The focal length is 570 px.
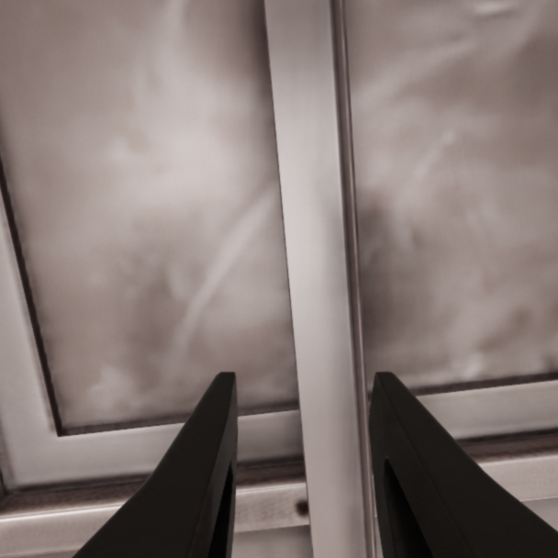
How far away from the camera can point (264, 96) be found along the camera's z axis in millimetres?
177

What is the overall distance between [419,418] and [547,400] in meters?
0.137

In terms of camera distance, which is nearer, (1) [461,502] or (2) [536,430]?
(1) [461,502]

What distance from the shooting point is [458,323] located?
19.6 cm

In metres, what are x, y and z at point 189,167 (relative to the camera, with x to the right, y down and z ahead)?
(-0.029, -0.036, 0.182)

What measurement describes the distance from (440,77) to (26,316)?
154 mm

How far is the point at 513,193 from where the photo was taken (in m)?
0.186

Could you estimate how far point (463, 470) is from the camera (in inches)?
2.78

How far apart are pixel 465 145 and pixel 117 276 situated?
0.122 meters

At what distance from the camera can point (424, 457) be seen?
0.073m

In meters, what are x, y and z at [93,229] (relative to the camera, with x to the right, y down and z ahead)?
(-0.061, -0.016, 0.186)

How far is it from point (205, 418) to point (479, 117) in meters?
0.141

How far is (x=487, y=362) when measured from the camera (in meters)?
0.200

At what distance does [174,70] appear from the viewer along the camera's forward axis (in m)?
0.175

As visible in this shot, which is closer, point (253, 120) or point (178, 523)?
point (178, 523)

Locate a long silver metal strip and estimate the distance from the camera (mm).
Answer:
(327, 182), 163 mm

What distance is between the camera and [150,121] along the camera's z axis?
0.178 m

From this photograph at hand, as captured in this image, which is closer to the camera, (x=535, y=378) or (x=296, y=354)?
(x=296, y=354)
